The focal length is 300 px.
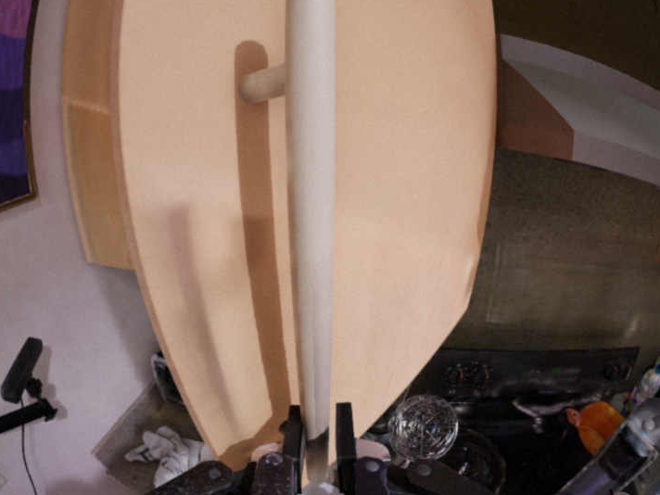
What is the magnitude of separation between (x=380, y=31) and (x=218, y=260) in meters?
0.124

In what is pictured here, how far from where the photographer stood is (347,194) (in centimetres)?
12.5

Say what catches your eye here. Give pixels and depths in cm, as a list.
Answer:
- wire strainer [391,431]: 54.7 cm

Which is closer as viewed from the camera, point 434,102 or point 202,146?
point 202,146

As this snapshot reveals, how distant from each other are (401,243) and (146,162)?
0.147 metres

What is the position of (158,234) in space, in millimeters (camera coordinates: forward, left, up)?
(69, 45, 4)

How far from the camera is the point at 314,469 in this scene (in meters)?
0.120

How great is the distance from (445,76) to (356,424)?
273 millimetres

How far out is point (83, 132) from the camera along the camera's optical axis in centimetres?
44.4

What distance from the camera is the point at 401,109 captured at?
14.2cm

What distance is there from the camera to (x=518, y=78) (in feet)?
0.827

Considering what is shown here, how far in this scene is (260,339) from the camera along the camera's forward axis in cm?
10.8

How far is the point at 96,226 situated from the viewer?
1.728ft

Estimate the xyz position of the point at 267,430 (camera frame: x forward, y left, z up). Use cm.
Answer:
(12.6, 3.1, -9.1)

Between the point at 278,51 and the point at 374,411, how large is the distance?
0.867 feet

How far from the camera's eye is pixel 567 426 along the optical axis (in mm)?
509

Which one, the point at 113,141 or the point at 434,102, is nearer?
the point at 113,141

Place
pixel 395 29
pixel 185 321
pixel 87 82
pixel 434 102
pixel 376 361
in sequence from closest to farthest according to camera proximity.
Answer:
pixel 185 321 < pixel 395 29 < pixel 434 102 < pixel 376 361 < pixel 87 82
